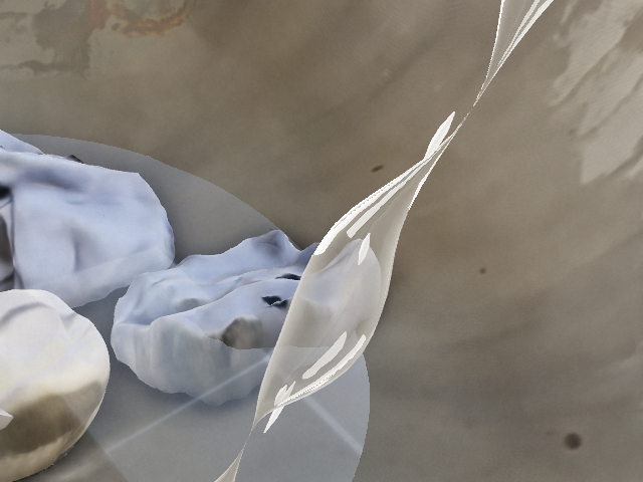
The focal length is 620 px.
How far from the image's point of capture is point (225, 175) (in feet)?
1.085

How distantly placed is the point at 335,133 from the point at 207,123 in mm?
71

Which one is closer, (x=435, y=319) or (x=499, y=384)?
(x=499, y=384)

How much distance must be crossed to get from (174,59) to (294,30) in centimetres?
7.1

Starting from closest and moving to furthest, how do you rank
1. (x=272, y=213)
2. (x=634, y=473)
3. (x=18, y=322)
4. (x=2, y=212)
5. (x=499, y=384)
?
(x=634, y=473), (x=18, y=322), (x=499, y=384), (x=2, y=212), (x=272, y=213)

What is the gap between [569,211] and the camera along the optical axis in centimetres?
26.8

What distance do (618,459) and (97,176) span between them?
23.2 centimetres

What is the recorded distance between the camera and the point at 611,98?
10.86 inches

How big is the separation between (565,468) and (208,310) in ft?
0.460

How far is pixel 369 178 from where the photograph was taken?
0.329 metres

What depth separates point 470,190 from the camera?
1.000ft

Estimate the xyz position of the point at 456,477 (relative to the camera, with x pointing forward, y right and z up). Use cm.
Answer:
(20.4, 4.5, -7.8)

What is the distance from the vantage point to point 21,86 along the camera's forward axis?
0.310 m

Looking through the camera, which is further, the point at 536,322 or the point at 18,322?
the point at 536,322

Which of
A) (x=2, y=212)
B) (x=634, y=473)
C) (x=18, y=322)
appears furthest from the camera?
(x=2, y=212)

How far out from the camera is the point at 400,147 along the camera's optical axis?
1.095 ft

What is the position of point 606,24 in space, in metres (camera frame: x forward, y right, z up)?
(0.287, 0.132, 0.100)

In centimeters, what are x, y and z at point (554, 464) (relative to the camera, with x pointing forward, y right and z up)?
(19.4, 7.3, -7.0)

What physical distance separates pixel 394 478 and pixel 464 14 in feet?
0.784

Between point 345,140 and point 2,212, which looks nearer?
point 2,212

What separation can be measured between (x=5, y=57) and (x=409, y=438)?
0.265m

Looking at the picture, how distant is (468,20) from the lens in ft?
1.077

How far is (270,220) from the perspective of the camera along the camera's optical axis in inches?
12.54
